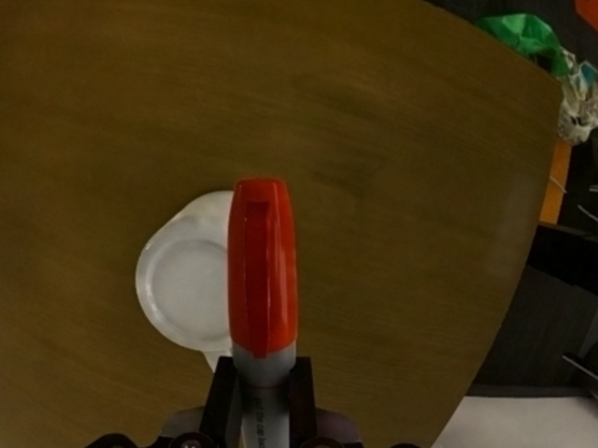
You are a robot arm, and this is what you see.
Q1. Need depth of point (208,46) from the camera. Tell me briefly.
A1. The depth of point (208,46) is 21.8 centimeters.

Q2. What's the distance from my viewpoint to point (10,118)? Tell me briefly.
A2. The depth of point (10,118) is 21.4 centimeters.

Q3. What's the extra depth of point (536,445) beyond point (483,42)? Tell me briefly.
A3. The difference in camera distance, point (536,445) minus point (483,42), is 47.8 centimeters.

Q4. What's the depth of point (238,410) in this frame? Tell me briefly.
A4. The camera sees point (238,410) at a depth of 9.2 centimeters.

